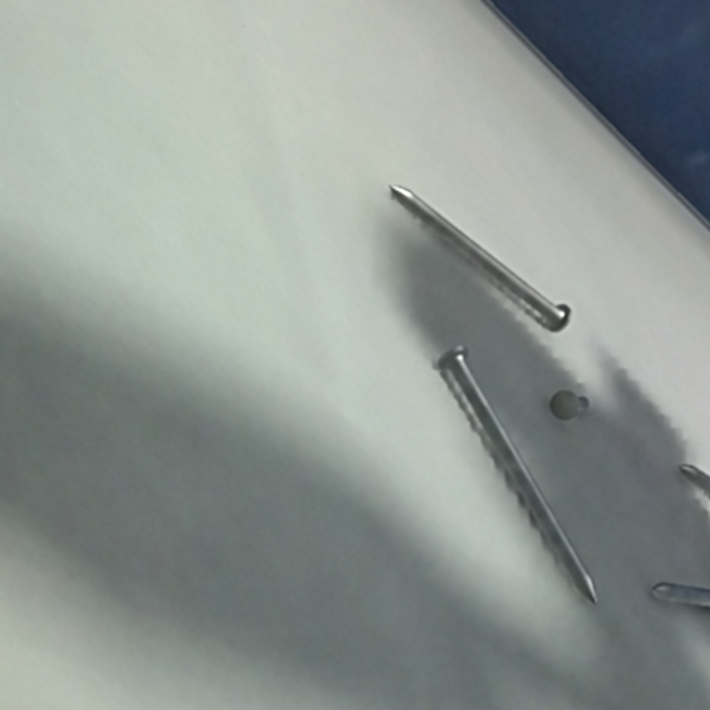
From the look of it, the long grey nail at (557, 315) is 91.3 centimeters from the camera.
Measured from the camera, the surface at (509, 82) is 104.3 centimeters away.
The camera sees the surface at (358, 64) at a depth of 93.2 centimeters.
Depth-wise, of the surface at (654, 357) and the surface at (202, 481), the nearer is the surface at (202, 481).
Measured from the camera, the surface at (336, 126) is 88.3 centimeters away.
Between the surface at (46, 15) and the surface at (551, 357), the more distant from the lens is the surface at (551, 357).
The distance from the long grey nail at (557, 315) to the surface at (551, 357) is 1.3 centimeters.
